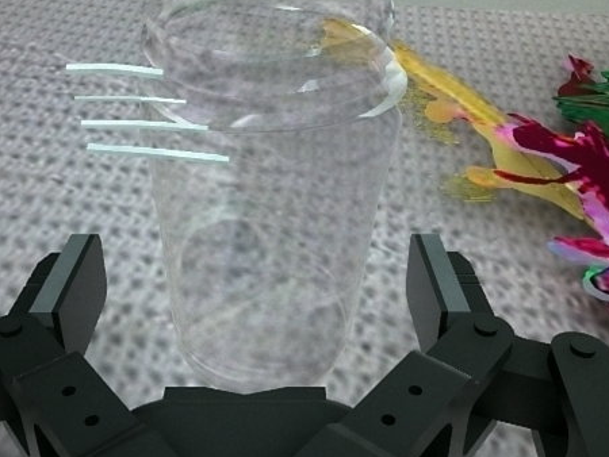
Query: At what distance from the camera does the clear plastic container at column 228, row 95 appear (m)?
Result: 0.125m
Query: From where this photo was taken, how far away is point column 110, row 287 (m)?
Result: 0.231m
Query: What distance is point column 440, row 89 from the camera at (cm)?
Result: 31.3cm
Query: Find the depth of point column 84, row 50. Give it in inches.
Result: 13.6in
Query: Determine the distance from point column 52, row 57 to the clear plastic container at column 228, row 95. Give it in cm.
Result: 25.2cm
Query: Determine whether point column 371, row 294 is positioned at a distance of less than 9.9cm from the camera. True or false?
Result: False
